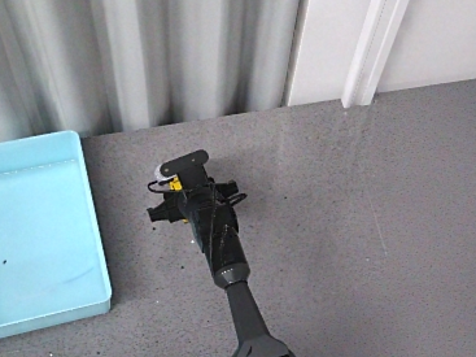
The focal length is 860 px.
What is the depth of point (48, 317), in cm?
139.0
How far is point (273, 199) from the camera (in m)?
1.621
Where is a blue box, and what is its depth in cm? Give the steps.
Pixel: (42, 274)
Edges: (3, 141), (37, 329)
Size in pixels = √((37 - 3)² + (329 - 141)²) = 191 px
Physical size ≈ 32.9 cm
Distance from the camera = focal length · physical size / size in pixels = 860 · 32.9 / 191 = 148.1 cm
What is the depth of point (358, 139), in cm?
170.3
